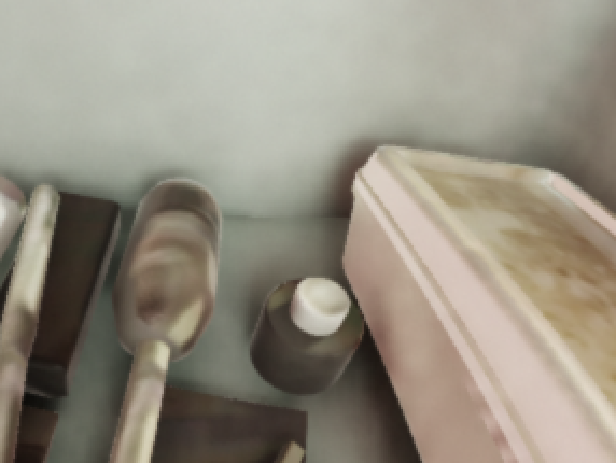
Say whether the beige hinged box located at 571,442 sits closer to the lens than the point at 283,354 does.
Yes.
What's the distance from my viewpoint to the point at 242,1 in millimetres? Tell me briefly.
100 millimeters from the camera.
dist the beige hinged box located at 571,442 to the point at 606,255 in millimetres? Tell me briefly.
Approximately 56 millimeters.
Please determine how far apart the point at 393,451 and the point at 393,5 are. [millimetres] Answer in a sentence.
I get 91 millimeters.
